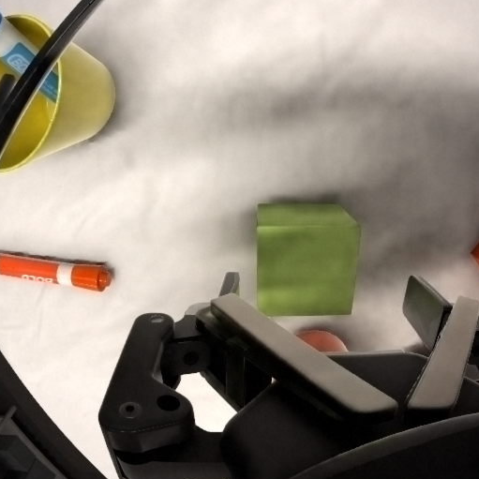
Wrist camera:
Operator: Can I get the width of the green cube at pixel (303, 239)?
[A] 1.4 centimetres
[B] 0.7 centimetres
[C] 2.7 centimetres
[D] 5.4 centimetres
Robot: D
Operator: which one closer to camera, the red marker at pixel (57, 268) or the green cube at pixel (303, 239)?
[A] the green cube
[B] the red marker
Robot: A
